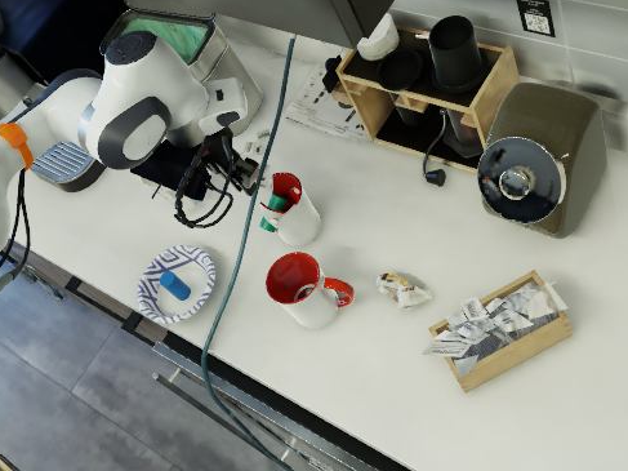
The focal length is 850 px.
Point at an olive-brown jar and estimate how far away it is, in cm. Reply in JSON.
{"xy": [582, 123], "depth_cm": 117.0}
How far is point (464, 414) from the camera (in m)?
1.211
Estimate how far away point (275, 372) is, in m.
1.359
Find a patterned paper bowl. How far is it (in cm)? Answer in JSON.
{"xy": [163, 305], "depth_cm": 150.9}
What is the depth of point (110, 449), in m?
2.425
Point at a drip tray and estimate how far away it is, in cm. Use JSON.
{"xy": [83, 183], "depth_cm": 172.4}
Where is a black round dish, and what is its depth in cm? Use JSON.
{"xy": [400, 79], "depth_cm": 131.6}
